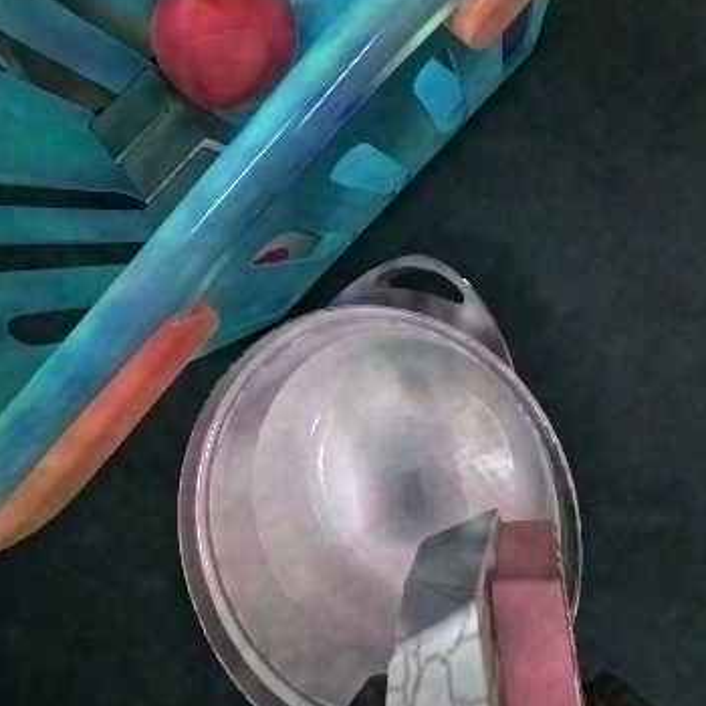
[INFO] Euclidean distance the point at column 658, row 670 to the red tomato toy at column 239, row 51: 26.0 centimeters
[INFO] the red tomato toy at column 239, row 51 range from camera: 18.9 centimeters
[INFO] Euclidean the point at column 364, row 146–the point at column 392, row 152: 6.8 centimeters
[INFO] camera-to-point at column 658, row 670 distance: 18.4 centimeters
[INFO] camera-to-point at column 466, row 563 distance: 9.1 centimeters
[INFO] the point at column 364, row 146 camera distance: 21.1 centimeters
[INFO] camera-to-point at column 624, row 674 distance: 18.9 centimeters
